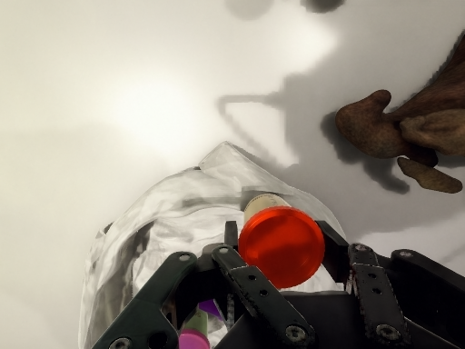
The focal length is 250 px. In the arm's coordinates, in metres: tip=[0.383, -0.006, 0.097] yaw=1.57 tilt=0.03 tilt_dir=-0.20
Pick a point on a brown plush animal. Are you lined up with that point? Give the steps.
Brown plush animal: pixel (440, 128)
Going straight down, the gripper lands at: (267, 215)
Gap right in the image ~ 0.143 m
Gap up in the image ~ 0.065 m
Image right, in the arm's axes = (cos(yaw), sin(yaw)) = (cos(1.57), sin(1.57)) = (0.001, 1.000)
Image up, in the arm's axes = (-sin(yaw), cos(yaw)) = (-1.000, 0.001)
Move = gap right * image right + gap up * image up = 0.143 * (0.001, 1.000) + 0.065 * (-1.000, 0.001) = (-0.065, 0.143) m
Goal = tip + move = (0.383, -0.006) + (-0.065, 0.143) = (0.318, 0.137) m
Distance to move = sqrt((-0.065)**2 + 0.143**2) = 0.157 m
Lined up (within 0.02 m)? 0.157 >= 0.02, so no
